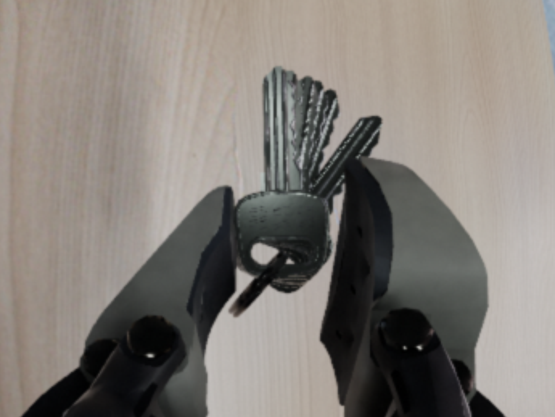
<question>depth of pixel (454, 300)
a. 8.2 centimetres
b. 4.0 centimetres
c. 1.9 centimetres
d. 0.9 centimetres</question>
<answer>a</answer>
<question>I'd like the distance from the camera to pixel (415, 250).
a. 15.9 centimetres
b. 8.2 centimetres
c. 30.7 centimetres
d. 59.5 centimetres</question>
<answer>b</answer>
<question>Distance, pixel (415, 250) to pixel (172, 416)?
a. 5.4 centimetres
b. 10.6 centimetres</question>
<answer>a</answer>
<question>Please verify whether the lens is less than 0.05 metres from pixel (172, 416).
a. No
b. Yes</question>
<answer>a</answer>
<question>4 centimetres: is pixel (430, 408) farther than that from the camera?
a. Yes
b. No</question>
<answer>a</answer>
